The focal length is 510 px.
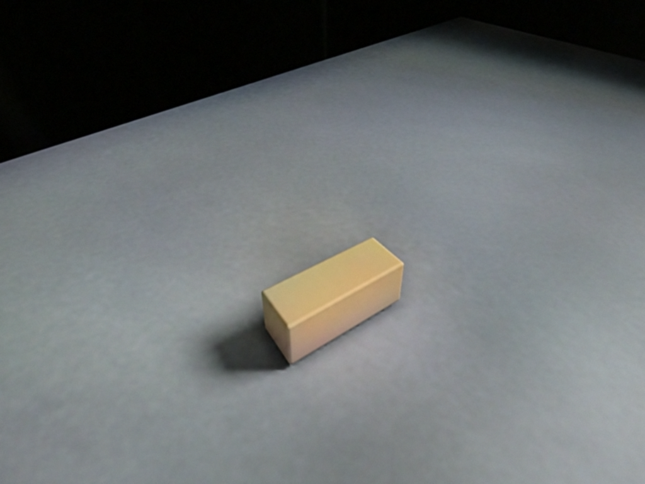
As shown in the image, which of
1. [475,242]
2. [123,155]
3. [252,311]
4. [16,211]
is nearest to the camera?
[252,311]

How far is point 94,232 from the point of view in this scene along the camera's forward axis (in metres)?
0.269

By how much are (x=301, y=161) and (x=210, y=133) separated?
3.08 inches

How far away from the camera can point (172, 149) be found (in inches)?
13.40

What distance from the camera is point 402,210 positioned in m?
0.282

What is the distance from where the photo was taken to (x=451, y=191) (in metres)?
0.297

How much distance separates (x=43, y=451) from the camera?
0.565ft

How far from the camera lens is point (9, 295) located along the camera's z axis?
0.760 feet

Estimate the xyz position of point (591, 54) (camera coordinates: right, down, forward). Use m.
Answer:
(0.257, -0.179, 0.481)

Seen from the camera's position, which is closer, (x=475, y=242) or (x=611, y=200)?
(x=475, y=242)

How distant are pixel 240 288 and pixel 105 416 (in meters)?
0.078

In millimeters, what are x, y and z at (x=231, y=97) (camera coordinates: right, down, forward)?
(-74, -116, 408)

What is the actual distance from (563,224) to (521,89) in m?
0.188

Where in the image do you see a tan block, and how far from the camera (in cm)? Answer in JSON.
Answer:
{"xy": [295, 329], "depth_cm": 18.6}

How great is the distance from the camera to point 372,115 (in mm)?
379

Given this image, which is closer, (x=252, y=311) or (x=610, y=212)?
(x=252, y=311)

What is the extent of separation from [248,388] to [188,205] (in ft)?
0.433

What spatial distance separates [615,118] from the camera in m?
0.372
